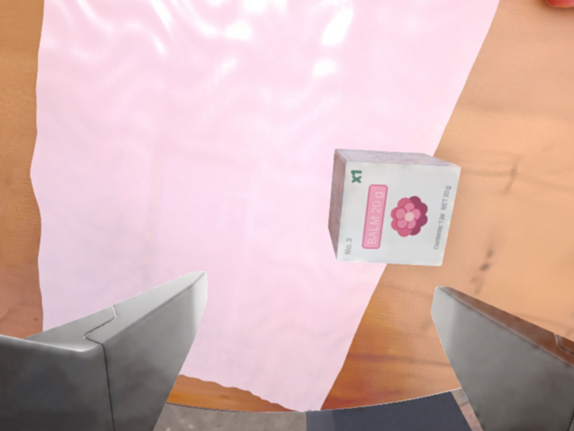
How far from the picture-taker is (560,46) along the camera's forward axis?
0.510ft

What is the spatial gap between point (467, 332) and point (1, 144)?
229 mm

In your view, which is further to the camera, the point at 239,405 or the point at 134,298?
the point at 239,405

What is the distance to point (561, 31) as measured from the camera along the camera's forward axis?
154 mm

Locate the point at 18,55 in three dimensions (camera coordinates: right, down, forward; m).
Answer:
(-0.132, -0.079, 0.164)

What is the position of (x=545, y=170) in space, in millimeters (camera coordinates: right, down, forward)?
(134, -23, 173)

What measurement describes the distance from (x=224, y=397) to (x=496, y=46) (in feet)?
0.835

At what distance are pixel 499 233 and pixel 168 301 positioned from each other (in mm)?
178

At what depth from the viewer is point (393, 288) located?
0.196 metres

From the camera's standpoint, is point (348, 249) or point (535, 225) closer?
point (348, 249)

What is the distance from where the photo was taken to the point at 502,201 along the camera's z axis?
0.179m

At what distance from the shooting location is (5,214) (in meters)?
0.190

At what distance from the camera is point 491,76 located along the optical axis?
160 millimetres

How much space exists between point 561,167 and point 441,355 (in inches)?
4.97

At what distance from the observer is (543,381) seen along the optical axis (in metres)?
0.066

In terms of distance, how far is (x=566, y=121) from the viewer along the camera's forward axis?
0.542 ft
